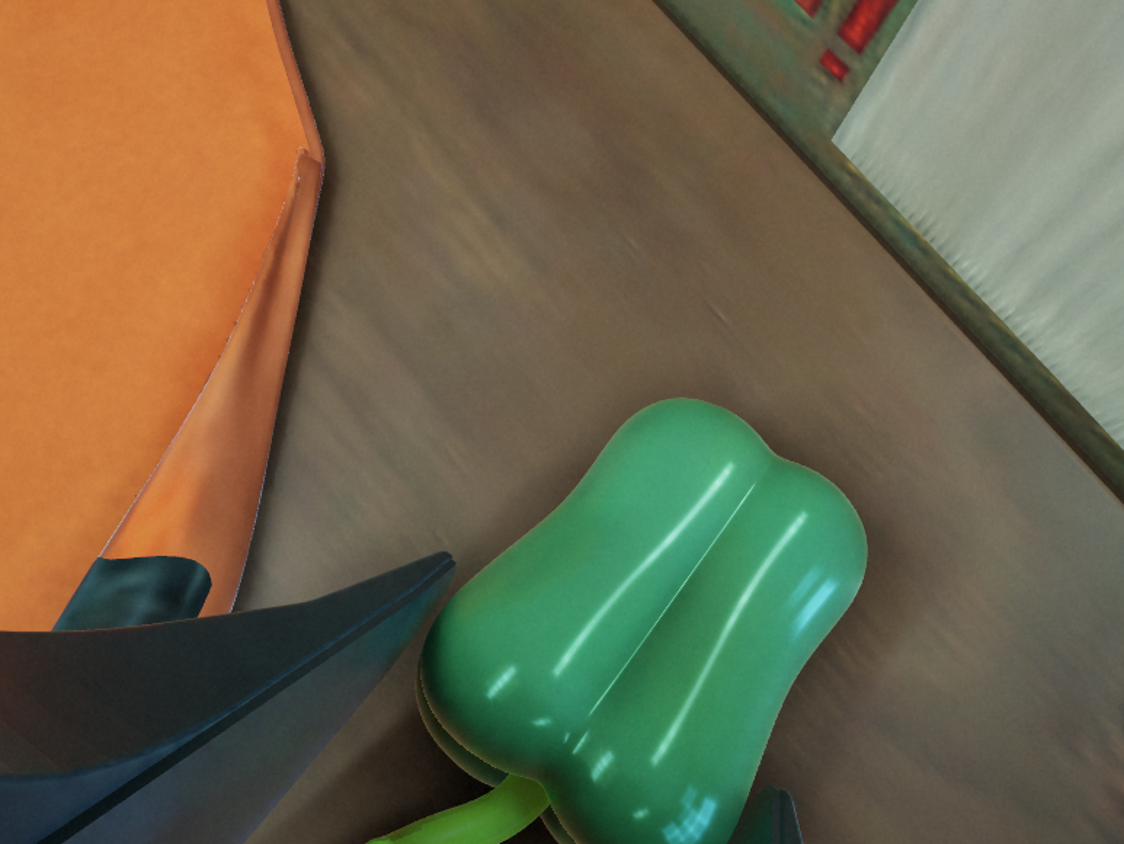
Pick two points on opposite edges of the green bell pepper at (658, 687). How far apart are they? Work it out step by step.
Actual size ≈ 4.0 cm
Edge pixels: (463, 586), (766, 743)
Size in the image = sqrt((766 - 463)^2 + (743 - 586)^2) = 341 px
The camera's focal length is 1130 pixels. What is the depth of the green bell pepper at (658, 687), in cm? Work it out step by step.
Distance = focal length * actual size / size in the image = 1130 * 4.0 / 341 = 13.3 cm
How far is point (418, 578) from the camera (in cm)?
14.1
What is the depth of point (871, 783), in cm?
16.4
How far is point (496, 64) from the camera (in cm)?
20.9
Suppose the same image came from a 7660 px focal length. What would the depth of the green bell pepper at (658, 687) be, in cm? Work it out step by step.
Distance = focal length * actual size / size in the image = 7660 * 4.0 / 341 = 89.9 cm
